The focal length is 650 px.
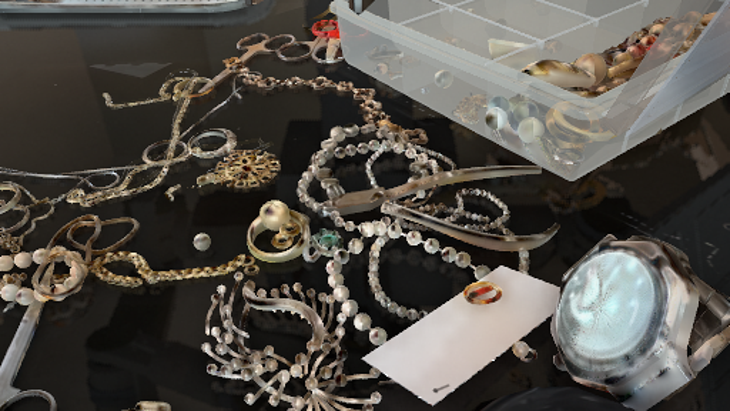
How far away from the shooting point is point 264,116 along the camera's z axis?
373mm

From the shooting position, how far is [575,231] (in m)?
0.280

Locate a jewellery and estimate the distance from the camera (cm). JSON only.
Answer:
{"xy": [340, 331], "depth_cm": 23.1}

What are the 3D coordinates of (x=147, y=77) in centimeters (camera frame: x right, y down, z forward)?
(-14.1, -8.3, 42.1)

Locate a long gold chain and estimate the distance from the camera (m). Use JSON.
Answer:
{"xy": [91, 199], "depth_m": 0.308}

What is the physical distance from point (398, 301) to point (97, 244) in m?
0.136

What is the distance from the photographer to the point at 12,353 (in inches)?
9.19

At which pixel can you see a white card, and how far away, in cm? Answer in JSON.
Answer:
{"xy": [476, 310], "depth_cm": 23.3}

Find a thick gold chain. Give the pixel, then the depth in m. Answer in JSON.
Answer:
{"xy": [94, 269], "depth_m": 0.268}

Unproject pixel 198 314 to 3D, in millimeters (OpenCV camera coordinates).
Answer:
(-64, 42, 249)

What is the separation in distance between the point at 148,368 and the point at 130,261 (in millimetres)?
62

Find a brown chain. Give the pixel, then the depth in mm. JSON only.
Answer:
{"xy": [56, 237], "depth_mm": 286}

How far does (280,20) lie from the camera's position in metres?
0.493

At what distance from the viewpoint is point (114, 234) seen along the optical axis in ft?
0.952

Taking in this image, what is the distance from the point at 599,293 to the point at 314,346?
0.097 metres

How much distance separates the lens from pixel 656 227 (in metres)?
0.280

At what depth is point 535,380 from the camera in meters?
0.218

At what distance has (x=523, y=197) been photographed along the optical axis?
301mm

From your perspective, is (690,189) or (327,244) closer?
(327,244)

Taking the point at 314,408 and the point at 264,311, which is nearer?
the point at 314,408

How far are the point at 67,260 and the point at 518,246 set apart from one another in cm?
18.6

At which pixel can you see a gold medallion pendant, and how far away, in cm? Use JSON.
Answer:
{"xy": [254, 166], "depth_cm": 32.7}

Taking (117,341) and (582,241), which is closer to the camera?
(117,341)
